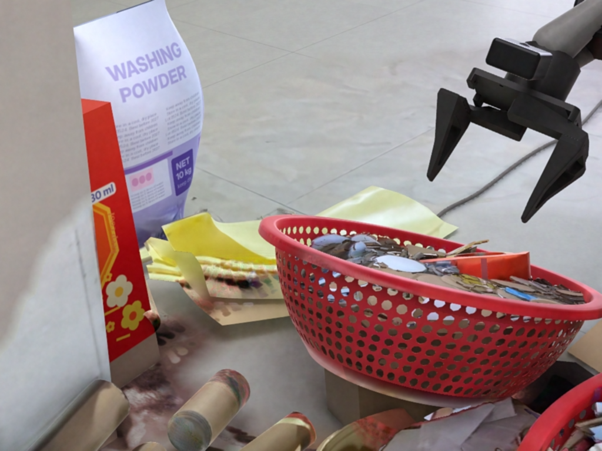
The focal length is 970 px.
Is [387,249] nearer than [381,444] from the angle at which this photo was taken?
No

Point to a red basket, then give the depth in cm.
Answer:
(273, 222), 124.0 cm

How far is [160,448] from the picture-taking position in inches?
46.79

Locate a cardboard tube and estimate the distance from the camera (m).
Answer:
[72, 434], 1.140 m

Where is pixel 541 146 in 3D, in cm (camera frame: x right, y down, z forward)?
(48.0, -15.8, 193.2)

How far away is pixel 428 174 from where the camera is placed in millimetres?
866

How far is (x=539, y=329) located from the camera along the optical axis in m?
1.083

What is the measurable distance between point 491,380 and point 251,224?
592mm

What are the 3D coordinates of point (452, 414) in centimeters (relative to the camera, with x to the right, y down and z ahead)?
(17.8, 22.1, 113.5)

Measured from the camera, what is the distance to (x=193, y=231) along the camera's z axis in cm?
148.8

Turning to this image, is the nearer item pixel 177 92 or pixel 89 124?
pixel 89 124

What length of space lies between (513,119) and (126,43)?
2.672 feet

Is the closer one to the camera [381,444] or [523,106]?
[523,106]

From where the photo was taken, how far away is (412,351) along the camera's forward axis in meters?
1.113

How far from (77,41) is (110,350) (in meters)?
0.473

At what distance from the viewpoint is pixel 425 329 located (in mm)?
1101

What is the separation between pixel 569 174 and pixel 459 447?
38.4cm

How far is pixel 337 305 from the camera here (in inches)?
43.21

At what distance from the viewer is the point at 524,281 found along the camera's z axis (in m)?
1.247
